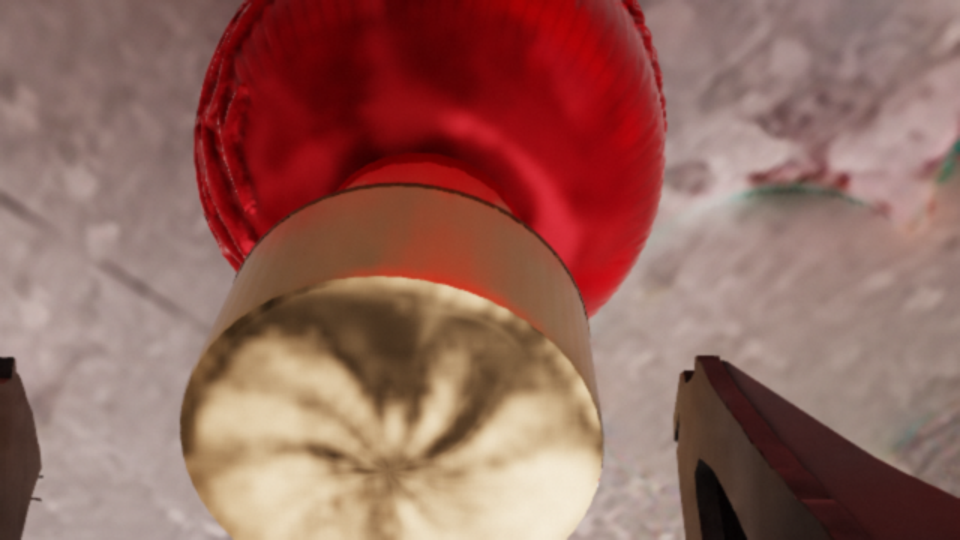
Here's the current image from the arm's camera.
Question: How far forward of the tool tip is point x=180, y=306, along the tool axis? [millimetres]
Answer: 222 millimeters

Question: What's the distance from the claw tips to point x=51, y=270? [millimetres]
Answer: 292 millimeters

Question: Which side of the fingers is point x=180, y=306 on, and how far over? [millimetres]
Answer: 95 millimeters left

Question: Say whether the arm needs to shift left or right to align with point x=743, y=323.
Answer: right

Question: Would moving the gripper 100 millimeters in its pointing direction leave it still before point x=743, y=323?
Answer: yes

